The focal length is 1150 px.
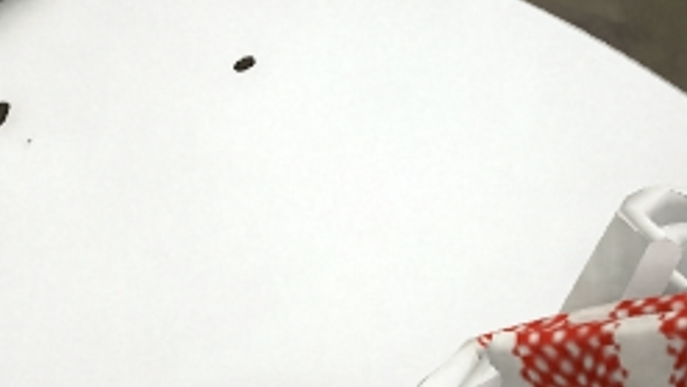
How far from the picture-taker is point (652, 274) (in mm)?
112

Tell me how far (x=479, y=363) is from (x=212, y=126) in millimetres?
339

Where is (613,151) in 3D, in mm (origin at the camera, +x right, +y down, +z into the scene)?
(102, -16, 443)

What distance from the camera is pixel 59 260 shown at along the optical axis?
0.421 metres

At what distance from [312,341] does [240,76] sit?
4.49 inches

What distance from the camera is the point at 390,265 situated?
1.383 ft

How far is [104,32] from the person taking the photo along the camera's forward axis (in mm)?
465

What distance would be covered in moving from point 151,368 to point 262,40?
143mm

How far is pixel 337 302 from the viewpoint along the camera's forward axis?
415 millimetres

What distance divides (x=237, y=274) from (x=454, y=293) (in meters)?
0.079

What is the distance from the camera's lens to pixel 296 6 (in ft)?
1.544

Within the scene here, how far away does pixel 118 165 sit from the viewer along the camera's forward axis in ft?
1.437

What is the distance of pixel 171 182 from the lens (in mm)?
435

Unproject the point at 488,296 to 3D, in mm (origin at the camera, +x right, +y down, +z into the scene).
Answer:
(52, 37, 417)

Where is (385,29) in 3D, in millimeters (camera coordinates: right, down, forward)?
(17, -66, 466)

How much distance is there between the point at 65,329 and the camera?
40.9 centimetres
